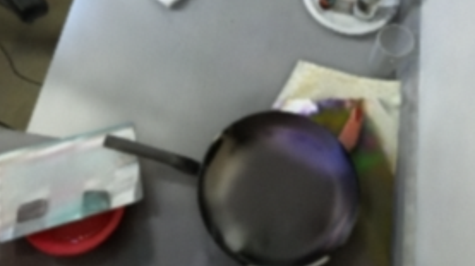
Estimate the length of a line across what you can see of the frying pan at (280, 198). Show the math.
Real size ≈ 27.8 cm
Edges: (201, 217), (293, 112)
Size in the image = √((293 - 201)² + (217 - 112)²) = 140 px
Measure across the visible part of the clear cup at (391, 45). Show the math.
Real size ≈ 12.0 cm
Edges: (371, 70), (406, 27)
Size in the image = √((406 - 371)² + (70 - 27)²) = 55 px
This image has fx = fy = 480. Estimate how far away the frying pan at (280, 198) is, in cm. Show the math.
Distance = focal length × real size / size in the image = 480 × 27.8 / 140 = 95.3 cm
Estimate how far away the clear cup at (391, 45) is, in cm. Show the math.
Distance = focal length × real size / size in the image = 480 × 12.0 / 55 = 104.7 cm
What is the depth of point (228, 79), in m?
1.07
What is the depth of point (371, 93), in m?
1.02
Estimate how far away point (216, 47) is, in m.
1.11
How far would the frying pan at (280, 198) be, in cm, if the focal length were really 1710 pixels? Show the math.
Distance = focal length × real size / size in the image = 1710 × 27.8 / 140 = 339.6 cm
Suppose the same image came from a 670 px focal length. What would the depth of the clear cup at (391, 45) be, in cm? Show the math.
Distance = focal length × real size / size in the image = 670 × 12.0 / 55 = 146.2 cm
